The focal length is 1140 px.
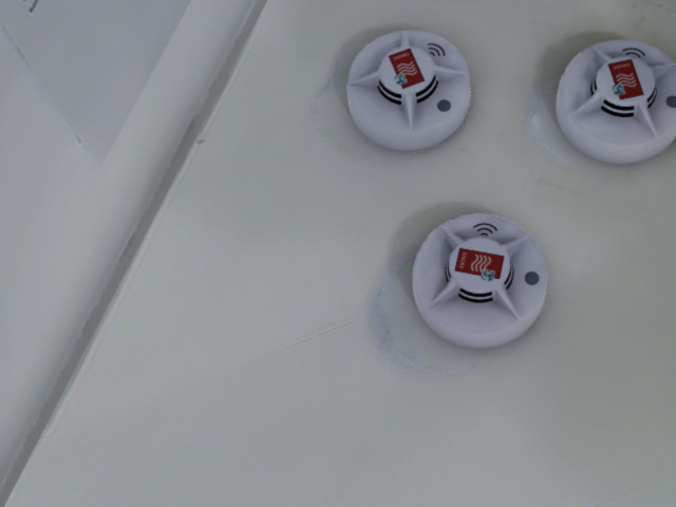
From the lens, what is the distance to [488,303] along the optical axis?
0.803 m

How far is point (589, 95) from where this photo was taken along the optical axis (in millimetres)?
860

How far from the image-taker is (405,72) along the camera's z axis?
2.847ft

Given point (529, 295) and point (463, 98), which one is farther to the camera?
point (463, 98)

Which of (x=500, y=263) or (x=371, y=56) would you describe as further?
(x=371, y=56)

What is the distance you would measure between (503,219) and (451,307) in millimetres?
79

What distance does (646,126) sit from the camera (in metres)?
0.843

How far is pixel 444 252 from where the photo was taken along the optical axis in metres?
0.822

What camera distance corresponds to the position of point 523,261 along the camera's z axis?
2.668ft

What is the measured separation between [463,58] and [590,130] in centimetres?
11.6

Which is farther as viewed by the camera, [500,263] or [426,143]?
[426,143]

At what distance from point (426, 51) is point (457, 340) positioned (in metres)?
0.234

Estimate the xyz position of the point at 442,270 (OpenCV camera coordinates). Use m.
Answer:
(0.074, 0.012, 0.816)

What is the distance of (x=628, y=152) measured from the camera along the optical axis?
0.849 meters

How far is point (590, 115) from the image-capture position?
85.4 cm

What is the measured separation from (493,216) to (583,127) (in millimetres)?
99

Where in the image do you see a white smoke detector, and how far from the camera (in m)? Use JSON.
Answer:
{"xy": [417, 108], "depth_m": 0.872}

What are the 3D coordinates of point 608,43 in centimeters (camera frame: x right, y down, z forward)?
(20.8, -16.1, 87.7)
